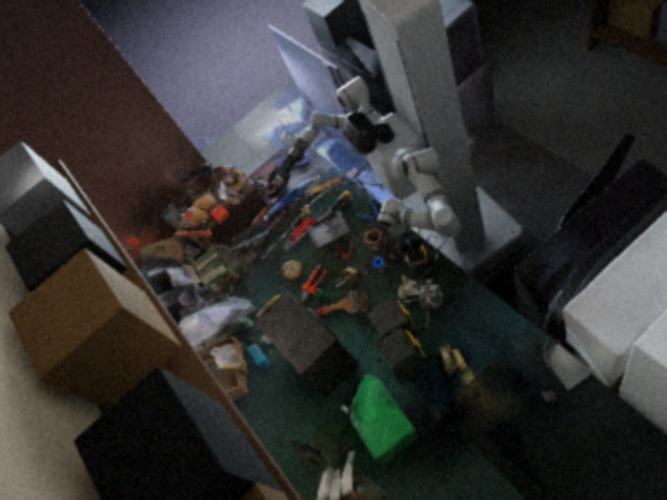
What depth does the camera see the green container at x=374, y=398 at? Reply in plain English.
The green container at x=374, y=398 sits about 1.9m away.

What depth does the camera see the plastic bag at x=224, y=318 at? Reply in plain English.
The plastic bag at x=224, y=318 sits about 2.3m away.

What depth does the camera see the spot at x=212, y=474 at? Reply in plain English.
The spot at x=212, y=474 sits about 0.9m away.

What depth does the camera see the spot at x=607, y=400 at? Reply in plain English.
The spot at x=607, y=400 sits about 1.8m away.

